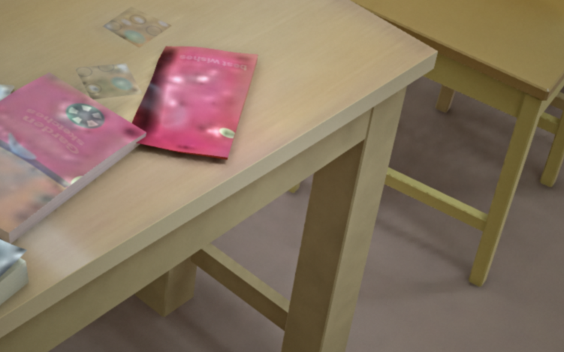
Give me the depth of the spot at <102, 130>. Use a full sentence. The spot at <102, 130> sits 149 cm from the camera.
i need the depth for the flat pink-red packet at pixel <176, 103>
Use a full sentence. Measured from the camera, the flat pink-red packet at pixel <176, 103> is 156 cm away.
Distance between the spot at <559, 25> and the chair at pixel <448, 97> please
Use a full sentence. The Euclidean distance from the spot at <559, 25> to the chair at pixel <448, 97> measures 56 cm.
